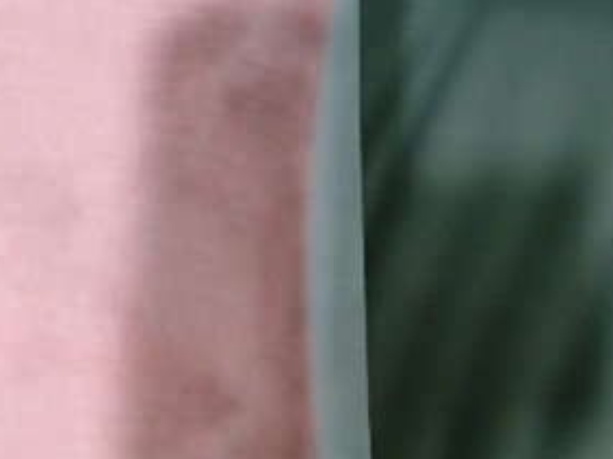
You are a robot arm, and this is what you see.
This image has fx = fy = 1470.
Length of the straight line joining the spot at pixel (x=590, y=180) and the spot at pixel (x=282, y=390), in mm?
about 193 mm
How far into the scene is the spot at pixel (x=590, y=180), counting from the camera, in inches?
about 11.1 in
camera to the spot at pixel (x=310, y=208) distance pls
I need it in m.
about 0.108 m
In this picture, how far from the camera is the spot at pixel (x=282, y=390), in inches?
about 3.9 in
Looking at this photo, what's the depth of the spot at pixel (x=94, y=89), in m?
about 0.103 m
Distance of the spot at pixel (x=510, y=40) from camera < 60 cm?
yes
